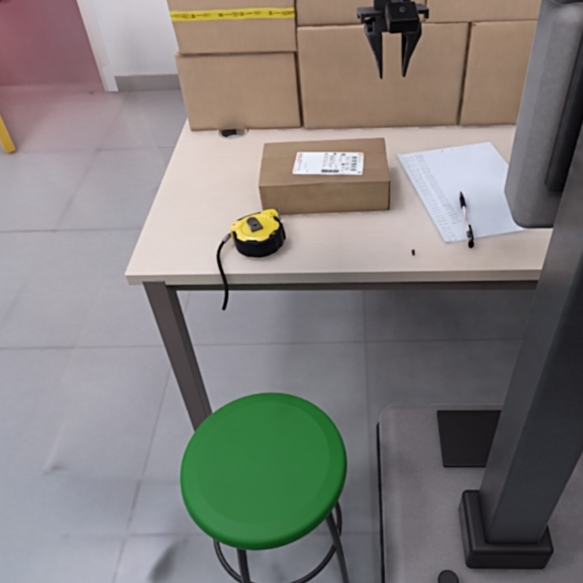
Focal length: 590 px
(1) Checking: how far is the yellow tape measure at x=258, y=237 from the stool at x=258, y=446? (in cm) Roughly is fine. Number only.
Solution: 38
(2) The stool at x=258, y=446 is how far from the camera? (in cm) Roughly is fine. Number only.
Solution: 110
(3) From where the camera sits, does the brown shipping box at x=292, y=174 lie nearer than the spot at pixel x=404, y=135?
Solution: yes
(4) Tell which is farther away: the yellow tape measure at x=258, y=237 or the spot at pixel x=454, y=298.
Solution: spot at pixel x=454, y=298
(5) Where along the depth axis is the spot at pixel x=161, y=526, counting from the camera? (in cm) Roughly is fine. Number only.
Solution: 150
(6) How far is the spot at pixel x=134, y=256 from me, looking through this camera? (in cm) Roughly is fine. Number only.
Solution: 108
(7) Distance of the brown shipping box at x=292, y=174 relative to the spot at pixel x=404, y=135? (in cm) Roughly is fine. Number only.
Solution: 35
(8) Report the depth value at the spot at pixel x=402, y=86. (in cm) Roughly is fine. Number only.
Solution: 126
